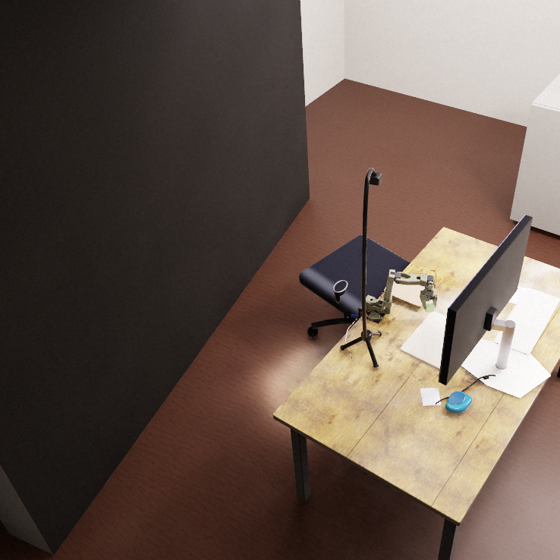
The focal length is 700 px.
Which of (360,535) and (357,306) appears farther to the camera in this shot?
(357,306)

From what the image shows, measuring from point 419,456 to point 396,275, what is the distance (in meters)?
0.761

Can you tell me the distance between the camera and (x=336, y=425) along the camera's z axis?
2.667 meters

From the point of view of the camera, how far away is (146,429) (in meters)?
3.456

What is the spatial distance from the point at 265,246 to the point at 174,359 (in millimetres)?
1061

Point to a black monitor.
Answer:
(464,322)

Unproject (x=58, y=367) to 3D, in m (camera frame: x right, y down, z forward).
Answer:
(-0.861, 0.341, 2.716)

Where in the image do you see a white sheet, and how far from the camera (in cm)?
(537, 304), 306.4 cm

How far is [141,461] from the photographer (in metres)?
3.319

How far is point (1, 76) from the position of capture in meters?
2.123

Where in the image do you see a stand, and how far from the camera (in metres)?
(376, 177), 2.464 metres

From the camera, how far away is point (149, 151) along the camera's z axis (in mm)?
2933

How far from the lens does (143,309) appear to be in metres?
3.187

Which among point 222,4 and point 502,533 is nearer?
point 502,533

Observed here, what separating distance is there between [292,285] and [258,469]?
1.271m

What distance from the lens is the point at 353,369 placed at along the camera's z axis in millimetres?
2870

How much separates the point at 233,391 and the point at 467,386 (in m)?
1.301

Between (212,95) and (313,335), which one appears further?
(313,335)

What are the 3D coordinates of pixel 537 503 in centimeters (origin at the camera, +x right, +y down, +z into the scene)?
(111.8, 96.9, 301.8)

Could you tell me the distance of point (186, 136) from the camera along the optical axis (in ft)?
10.393
